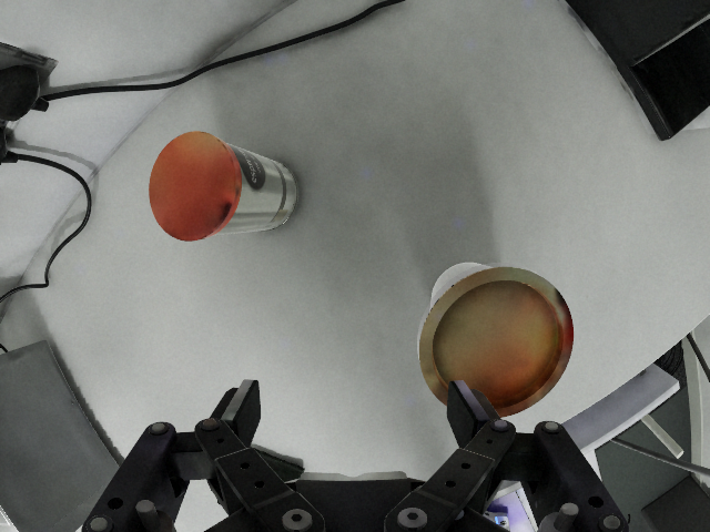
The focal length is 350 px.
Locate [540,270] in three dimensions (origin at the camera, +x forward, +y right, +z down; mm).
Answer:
(311, 183, 5)

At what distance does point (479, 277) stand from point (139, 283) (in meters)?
0.401

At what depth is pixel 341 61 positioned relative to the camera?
0.314 meters

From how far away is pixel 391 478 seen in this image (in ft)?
0.287

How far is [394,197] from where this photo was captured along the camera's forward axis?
32.5 centimetres

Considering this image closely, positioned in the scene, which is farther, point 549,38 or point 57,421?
point 57,421

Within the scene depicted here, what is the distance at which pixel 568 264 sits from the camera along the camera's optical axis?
0.305 meters

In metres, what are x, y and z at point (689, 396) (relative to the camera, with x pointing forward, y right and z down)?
(1.068, 1.654, 0.645)

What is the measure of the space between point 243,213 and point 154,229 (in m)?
0.212

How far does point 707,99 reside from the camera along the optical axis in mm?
221

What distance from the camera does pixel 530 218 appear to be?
30.6cm

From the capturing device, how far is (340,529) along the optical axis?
0.067 m

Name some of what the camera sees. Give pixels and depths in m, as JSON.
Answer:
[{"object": "canister lid", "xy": [198, 210], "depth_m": 0.215}, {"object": "silver canister", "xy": [279, 193], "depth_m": 0.289}]

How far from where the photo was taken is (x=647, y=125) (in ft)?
0.871

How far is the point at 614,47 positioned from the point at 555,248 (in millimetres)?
233

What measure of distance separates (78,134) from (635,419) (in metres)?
0.832

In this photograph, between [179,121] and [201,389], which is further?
[201,389]

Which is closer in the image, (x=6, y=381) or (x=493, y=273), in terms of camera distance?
(x=493, y=273)
